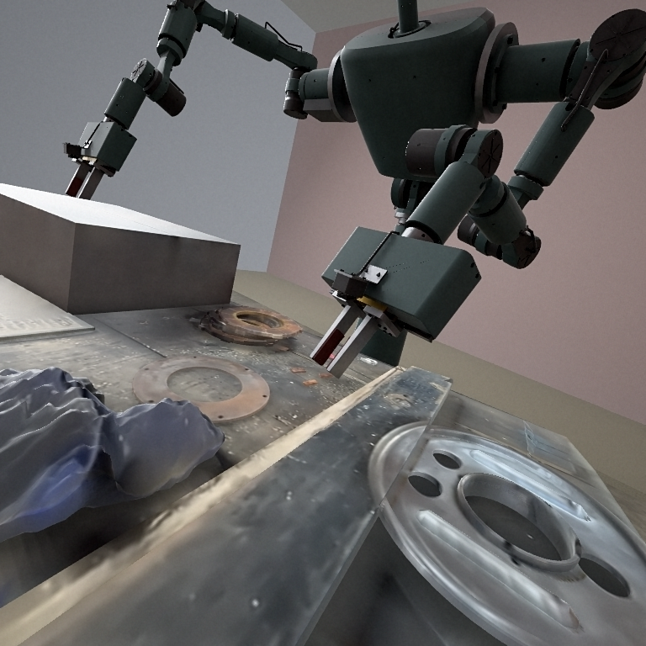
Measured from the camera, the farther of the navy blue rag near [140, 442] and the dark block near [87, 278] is the dark block.
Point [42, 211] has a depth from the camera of 35.9 cm.
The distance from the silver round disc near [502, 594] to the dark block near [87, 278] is 41.2 cm.
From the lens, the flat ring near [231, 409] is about 25.7 cm away.
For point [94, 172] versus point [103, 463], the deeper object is point [94, 172].
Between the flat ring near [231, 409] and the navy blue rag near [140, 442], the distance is 7.8 cm.
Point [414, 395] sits 32.9 cm from the camera.
